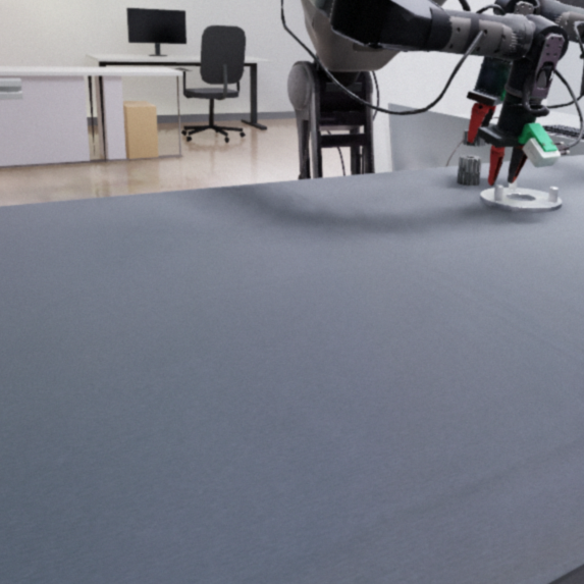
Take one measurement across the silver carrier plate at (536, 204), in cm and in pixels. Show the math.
Real size ≈ 13.6 cm
Edges: (488, 189), (561, 203)
Size in the image = √((561 - 488)² + (203 - 189)²) = 74 px
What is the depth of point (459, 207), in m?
1.078
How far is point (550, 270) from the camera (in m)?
0.810
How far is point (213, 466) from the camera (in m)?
0.428
